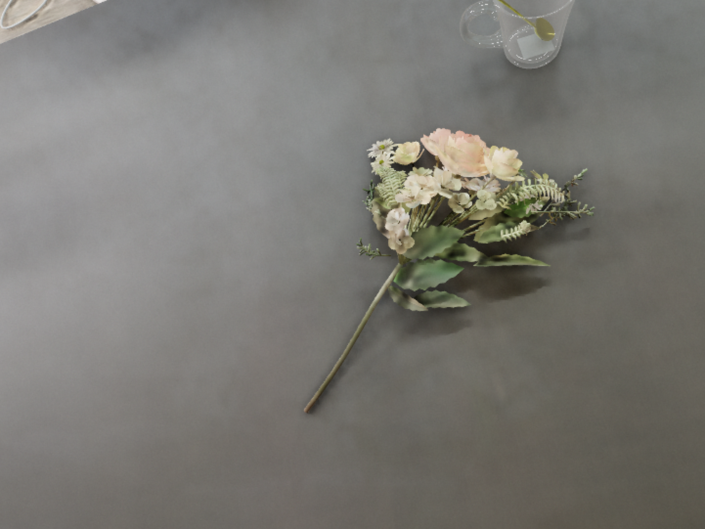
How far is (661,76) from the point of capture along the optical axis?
0.587 meters

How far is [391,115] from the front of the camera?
653mm

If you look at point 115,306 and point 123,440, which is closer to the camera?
point 123,440

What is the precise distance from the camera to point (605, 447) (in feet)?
1.683

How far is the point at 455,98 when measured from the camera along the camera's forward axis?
639 millimetres

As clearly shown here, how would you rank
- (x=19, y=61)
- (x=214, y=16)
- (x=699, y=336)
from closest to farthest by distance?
(x=699, y=336) → (x=214, y=16) → (x=19, y=61)

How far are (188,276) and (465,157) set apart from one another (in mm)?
342

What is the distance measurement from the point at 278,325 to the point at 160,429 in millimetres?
169

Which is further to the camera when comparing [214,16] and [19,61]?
[19,61]

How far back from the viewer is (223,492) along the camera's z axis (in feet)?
1.920

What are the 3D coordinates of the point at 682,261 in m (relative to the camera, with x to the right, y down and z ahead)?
(0.299, -0.003, 0.537)

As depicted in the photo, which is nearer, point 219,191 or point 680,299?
point 680,299

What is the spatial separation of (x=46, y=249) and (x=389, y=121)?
46.6 cm

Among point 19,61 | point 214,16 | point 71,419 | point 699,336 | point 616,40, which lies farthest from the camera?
point 19,61

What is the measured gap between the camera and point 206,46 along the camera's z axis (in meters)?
0.752

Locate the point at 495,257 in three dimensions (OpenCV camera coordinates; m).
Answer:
(0.135, -0.007, 0.554)

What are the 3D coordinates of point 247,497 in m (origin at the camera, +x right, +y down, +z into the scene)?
(-0.104, 0.230, 0.578)

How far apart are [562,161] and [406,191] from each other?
174 mm

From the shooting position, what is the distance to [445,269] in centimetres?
54.2

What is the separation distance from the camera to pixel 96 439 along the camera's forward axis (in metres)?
0.636

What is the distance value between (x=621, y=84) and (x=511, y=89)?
0.107 metres

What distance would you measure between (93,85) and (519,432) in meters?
0.700

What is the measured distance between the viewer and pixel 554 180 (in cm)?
58.6
